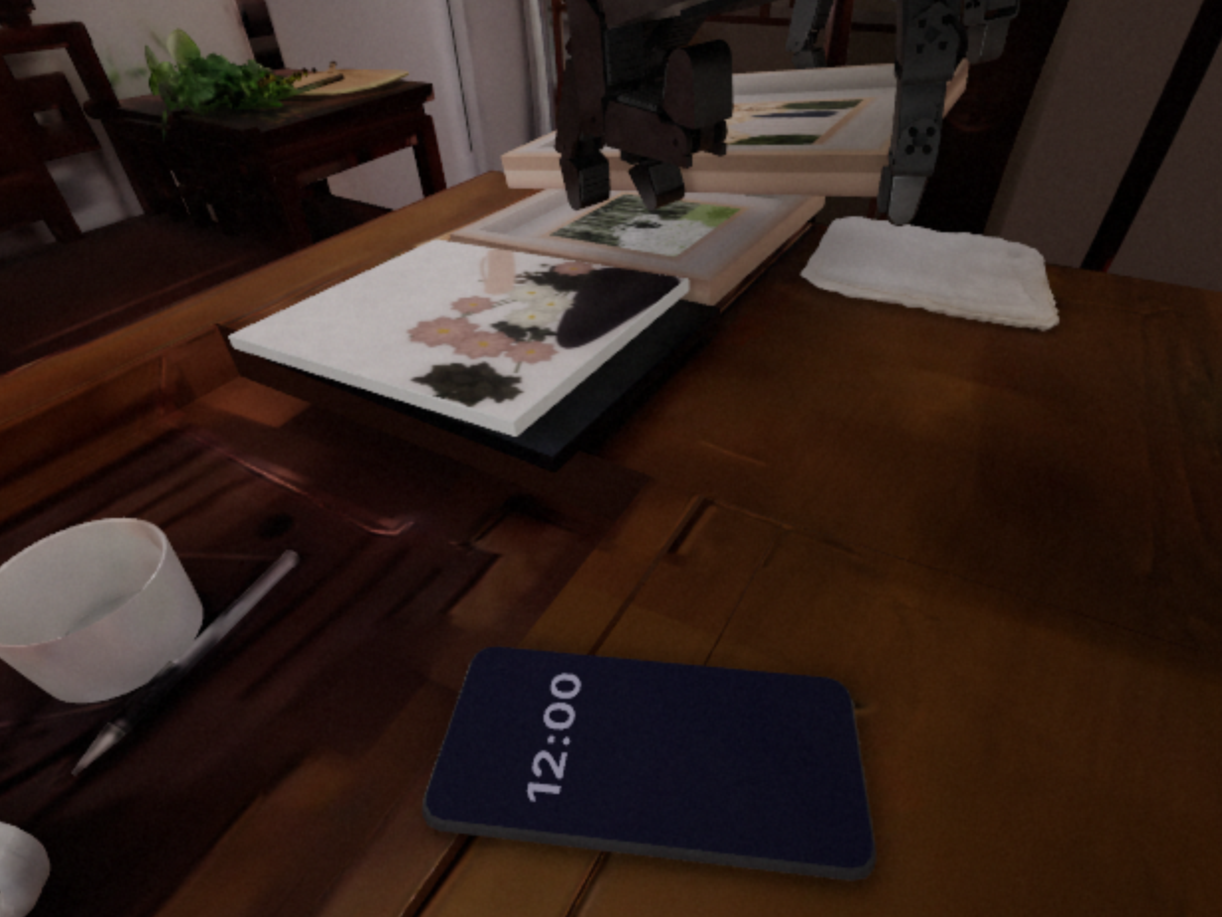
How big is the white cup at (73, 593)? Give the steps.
Actual size ≈ 8.9 cm
Endpoints: (46, 538), (124, 694)
Size in pixels = sqrt((124 - 46)^2 + (694 - 538)^2) = 174 px
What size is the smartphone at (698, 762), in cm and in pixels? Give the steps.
Actual size ≈ 15.1 cm
Endpoints: (446, 732), (864, 782)
Size in pixels = sqrt((864 - 446)^2 + (782 - 732)^2) = 421 px
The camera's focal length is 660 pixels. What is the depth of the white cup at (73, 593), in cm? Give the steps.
Distance from the camera = focal length * actual size / size in pixels = 660 * 8.9 / 174 = 33.8 cm
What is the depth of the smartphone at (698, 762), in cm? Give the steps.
Distance from the camera = focal length * actual size / size in pixels = 660 * 15.1 / 421 = 23.7 cm
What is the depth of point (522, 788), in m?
0.227
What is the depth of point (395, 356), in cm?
40.9
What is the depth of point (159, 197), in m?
1.366
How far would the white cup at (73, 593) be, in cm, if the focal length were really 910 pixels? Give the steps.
Distance from the camera = focal length * actual size / size in pixels = 910 * 8.9 / 174 = 46.5 cm
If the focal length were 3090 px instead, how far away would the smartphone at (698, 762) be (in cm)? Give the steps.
Distance from the camera = focal length * actual size / size in pixels = 3090 * 15.1 / 421 = 110.8 cm
